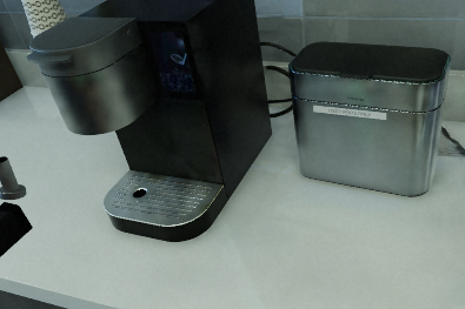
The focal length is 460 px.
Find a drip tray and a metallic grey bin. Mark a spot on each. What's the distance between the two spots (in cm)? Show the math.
Drip tray: pixel (146, 205), depth ≈ 78.6 cm
Metallic grey bin: pixel (376, 143), depth ≈ 74.9 cm
Offset across the image ≈ 39.6 cm
Depth offset = 78.6 − 74.9 = 3.7 cm
Distance = √(offset across the image² + depth offset²) = √(39.6² + 3.7²) = 39.8 cm
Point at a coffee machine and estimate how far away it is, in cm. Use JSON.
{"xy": [204, 40], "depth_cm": 67.6}
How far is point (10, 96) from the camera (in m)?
1.286
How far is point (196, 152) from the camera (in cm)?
78.1
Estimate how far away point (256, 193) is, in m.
0.842
